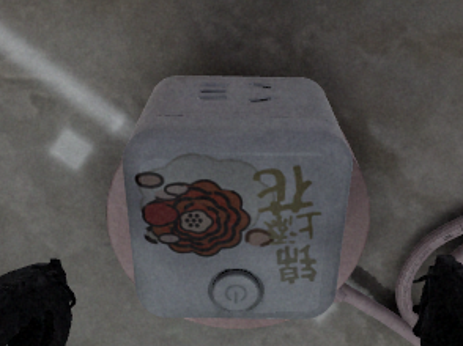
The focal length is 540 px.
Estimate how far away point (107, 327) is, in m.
0.273
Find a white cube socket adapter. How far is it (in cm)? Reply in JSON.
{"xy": [284, 158], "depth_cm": 13.0}
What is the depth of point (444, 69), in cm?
20.7
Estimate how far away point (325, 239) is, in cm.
14.2
